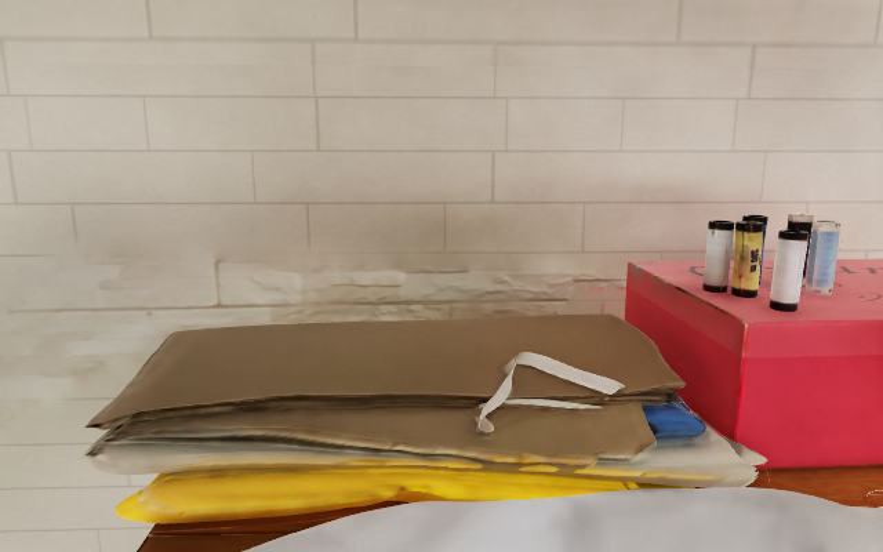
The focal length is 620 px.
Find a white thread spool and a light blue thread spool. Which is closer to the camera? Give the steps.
White thread spool: pixel (795, 258), depth ~ 42.7 cm
Light blue thread spool: pixel (825, 236), depth ~ 47.4 cm
Depths: 42.7 < 47.4
Closer: white thread spool
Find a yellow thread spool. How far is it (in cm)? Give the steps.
Pixel: (749, 254)
Endpoints: (744, 297), (749, 220)
Span in the image = sqrt((749 - 744)**2 + (297 - 220)**2) = 77 px
Physical span ~ 5.8 cm
Depth = focal length * physical span / span in the image = 620 * 5.8 / 77 = 46.7 cm
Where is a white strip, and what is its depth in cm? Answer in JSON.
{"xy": [491, 405], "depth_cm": 39.2}
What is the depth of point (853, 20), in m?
0.67
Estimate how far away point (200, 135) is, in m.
0.66
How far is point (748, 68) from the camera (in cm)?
67.1
